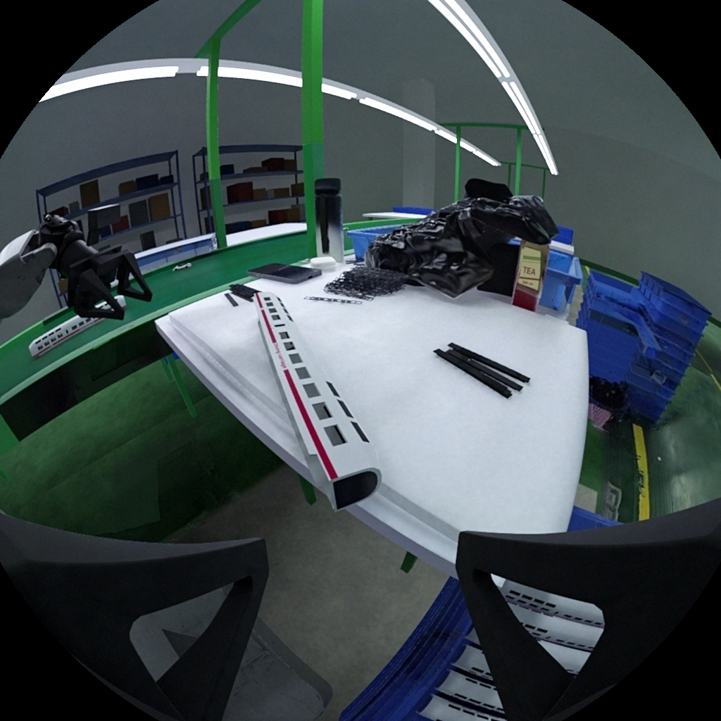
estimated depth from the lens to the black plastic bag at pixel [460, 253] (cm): 40.0
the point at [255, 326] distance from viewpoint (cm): 35.2
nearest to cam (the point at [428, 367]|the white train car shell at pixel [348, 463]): white train car shell at pixel [348, 463]
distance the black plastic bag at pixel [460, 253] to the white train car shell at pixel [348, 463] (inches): 14.9
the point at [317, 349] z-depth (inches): 11.8
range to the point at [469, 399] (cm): 22.6
